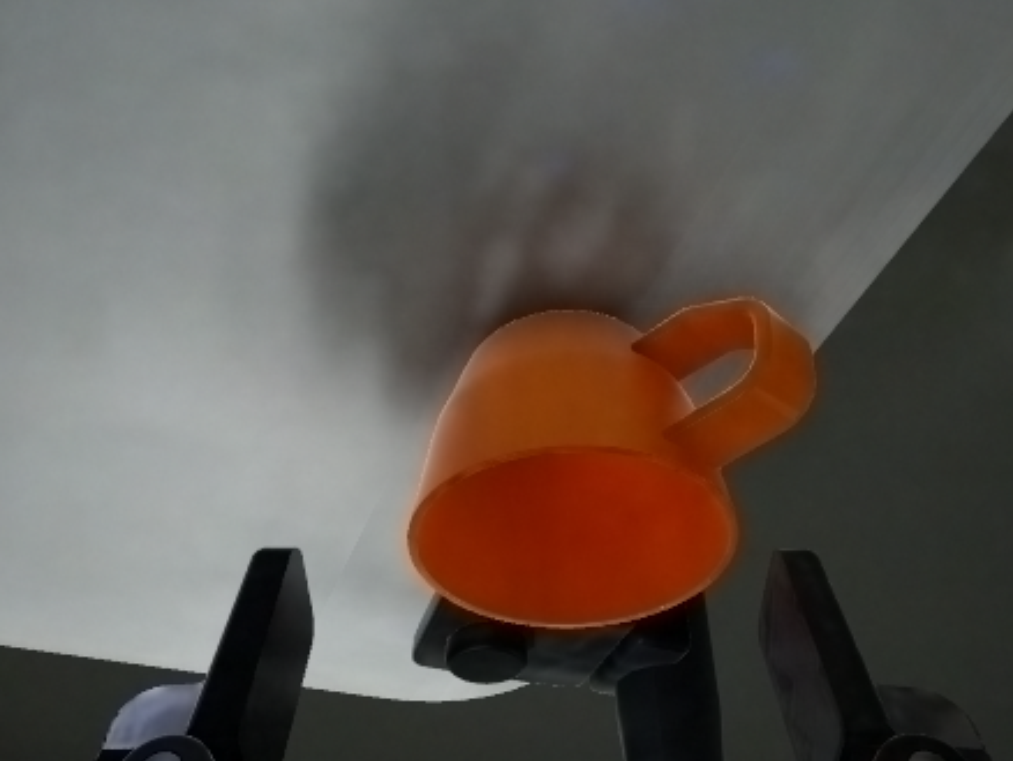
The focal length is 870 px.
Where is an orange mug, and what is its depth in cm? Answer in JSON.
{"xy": [535, 426], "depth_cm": 13.1}
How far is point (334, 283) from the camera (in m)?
0.156
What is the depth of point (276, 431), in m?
0.187
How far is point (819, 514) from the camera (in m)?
1.491
